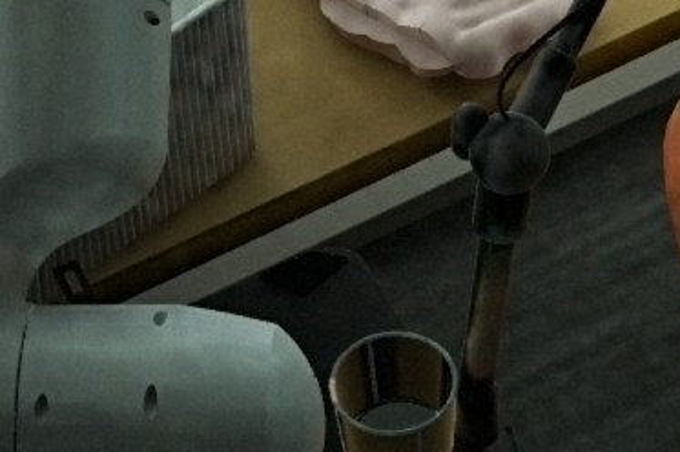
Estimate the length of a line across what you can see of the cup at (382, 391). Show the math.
Real size ≈ 7.0 cm
Edges: (330, 391), (457, 391)
Size in the image = 457 - 330 = 127 px
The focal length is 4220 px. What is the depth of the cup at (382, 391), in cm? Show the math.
Depth = focal length × real size / size in the image = 4220 × 7.0 / 127 = 232.6 cm
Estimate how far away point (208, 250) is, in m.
2.513
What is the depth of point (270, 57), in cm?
259.3
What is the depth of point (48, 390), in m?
1.837
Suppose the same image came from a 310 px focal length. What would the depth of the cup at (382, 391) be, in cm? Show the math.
Depth = focal length × real size / size in the image = 310 × 7.0 / 127 = 17.1 cm
